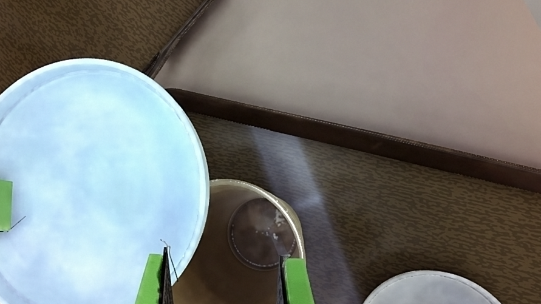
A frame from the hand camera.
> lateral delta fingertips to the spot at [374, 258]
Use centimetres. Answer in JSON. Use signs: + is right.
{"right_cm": 11.7}
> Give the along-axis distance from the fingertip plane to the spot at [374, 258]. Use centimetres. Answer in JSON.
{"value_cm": 21.4}
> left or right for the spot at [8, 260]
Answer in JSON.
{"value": "left"}
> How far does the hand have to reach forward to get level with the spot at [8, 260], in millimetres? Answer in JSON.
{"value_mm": 55}
